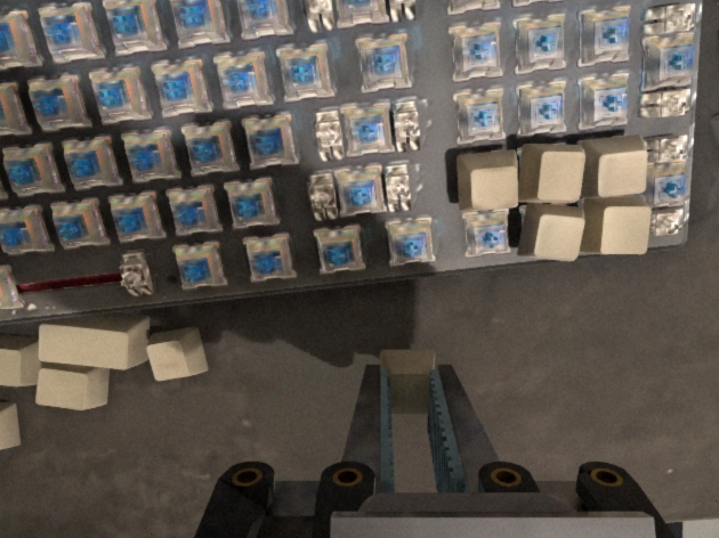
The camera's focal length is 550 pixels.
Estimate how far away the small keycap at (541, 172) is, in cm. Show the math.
Real size ≈ 1.9 cm
Opposite edges: (519, 172), (582, 174)
Size in pixels = √((582 − 519)² + (174 − 172)²) = 63 px
Depth = focal length × real size ÷ size in pixels = 550 × 1.9 ÷ 63 = 16.6 cm
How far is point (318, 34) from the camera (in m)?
0.17
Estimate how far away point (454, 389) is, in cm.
16.1
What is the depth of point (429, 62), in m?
0.17
